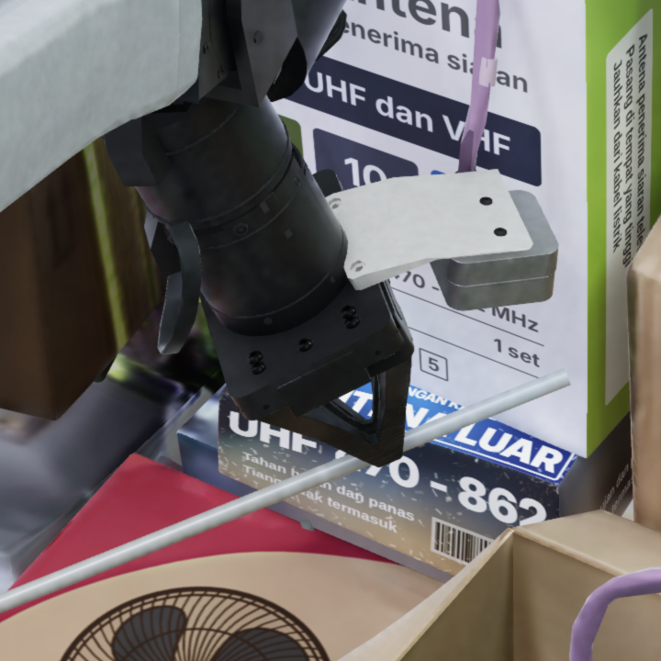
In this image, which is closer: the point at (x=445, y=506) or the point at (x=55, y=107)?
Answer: point at (x=55, y=107)
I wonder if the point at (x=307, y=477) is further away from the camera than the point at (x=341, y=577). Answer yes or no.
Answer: No.
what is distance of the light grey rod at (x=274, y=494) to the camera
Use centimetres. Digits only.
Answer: 99.8
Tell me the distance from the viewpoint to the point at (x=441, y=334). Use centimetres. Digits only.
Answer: 108.6
